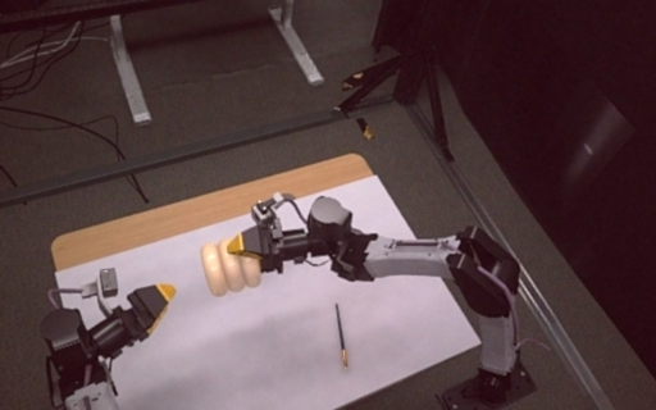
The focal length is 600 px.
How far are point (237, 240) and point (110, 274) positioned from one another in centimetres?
21.9

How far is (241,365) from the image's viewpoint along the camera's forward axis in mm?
1236

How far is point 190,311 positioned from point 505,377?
2.138ft

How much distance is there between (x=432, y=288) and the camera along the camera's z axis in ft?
4.600

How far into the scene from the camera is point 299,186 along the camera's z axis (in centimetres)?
154.3

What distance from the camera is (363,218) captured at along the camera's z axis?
1.489 m

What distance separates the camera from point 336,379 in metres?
1.246

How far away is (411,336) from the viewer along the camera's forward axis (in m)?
1.326

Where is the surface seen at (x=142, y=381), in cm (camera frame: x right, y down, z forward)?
(-36.5, 34.8, 119.1)

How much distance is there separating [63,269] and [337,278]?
60.6 centimetres

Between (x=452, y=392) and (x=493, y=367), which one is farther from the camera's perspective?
(x=452, y=392)

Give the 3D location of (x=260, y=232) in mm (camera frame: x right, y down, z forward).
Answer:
(-122, 50, 1091)

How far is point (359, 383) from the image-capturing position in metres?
1.248

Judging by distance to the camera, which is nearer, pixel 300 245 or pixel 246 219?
pixel 300 245

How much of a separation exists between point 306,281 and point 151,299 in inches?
18.24

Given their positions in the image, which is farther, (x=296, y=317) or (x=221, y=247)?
(x=296, y=317)

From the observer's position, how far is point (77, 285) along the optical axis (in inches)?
50.64
